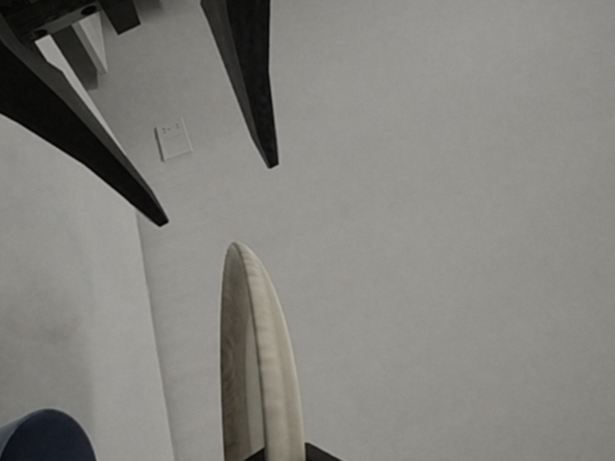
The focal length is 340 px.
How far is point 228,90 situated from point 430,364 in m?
1.035

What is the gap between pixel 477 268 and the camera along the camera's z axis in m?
0.713

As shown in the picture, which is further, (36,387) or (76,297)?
(76,297)

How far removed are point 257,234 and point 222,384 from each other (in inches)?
21.35

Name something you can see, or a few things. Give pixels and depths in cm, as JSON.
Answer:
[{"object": "beige plate", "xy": [248, 382], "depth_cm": 24.1}]

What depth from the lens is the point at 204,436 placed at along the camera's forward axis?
1.738 ft

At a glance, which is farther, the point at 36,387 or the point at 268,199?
the point at 268,199

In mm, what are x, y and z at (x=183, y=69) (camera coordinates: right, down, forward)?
(-471, -577, 1281)

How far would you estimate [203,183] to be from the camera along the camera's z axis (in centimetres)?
90.9

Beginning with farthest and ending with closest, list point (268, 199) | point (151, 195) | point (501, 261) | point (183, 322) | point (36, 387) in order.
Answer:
point (268, 199)
point (501, 261)
point (183, 322)
point (36, 387)
point (151, 195)

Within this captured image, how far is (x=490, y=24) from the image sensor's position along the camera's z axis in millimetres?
1289

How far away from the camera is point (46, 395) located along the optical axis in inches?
11.63

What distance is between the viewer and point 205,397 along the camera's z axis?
0.570 metres

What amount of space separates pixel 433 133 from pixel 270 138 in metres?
0.913

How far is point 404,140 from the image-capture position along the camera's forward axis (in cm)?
96.3

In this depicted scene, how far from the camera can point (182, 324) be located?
0.661m

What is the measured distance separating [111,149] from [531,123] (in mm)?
1083

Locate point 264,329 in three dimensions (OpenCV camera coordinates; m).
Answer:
(-0.017, 0.037, 0.117)
